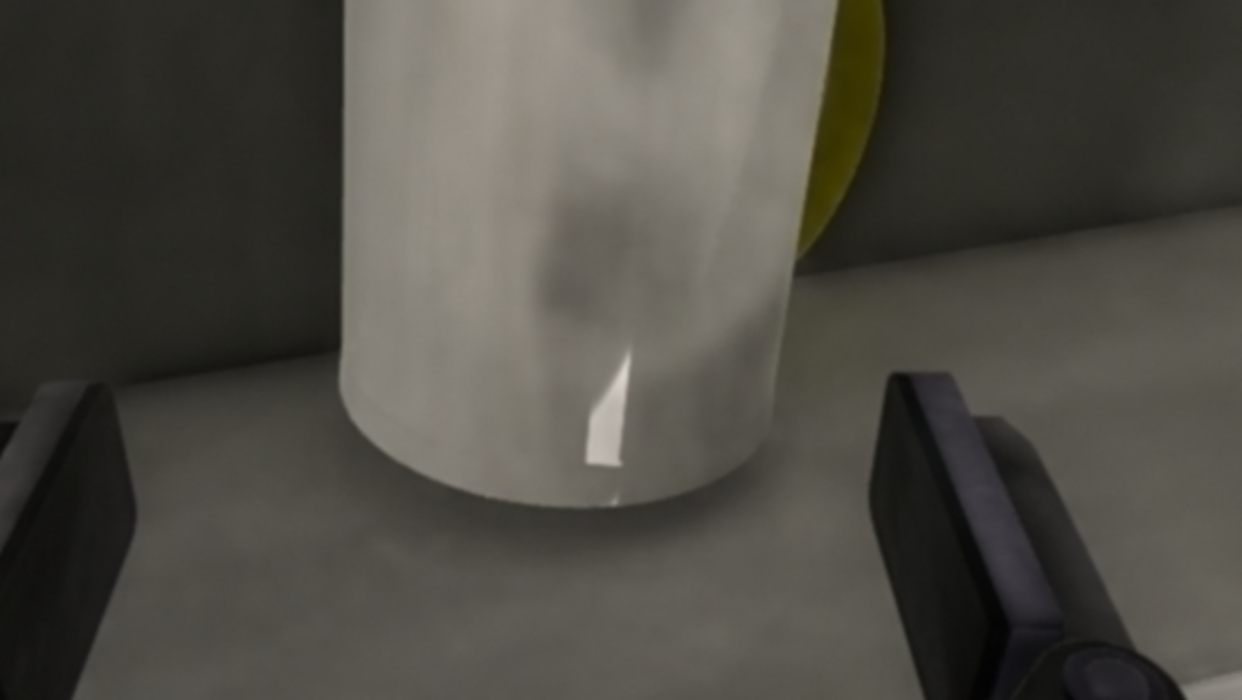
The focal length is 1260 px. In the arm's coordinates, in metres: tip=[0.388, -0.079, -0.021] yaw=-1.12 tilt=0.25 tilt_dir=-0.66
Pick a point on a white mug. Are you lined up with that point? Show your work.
White mug: pixel (507, 10)
Going straight down, the gripper lands at: (458, 233)
Error right in the image ≈ 0.008 m
Error up in the image ≈ 0.034 m
Image right, in the arm's axes = (cos(yaw), sin(yaw)) = (cos(-1.12), sin(-1.12)) = (0.436, -0.900)
Image up, in the arm's axes = (-sin(yaw), cos(yaw)) = (0.900, 0.436)
Move = error right × image right + error up × image up = 0.008 × (0.436, -0.900) + 0.034 × (0.900, 0.436) = (0.034, 0.008) m
Target = tip + move = (0.388, -0.079) + (0.034, 0.008) = (0.422, -0.071) m
Distance to move = √(0.034² + 0.008²) = 0.035 m
Lined up (within 0.02 m)? 0.035 ≥ 0.02, so no
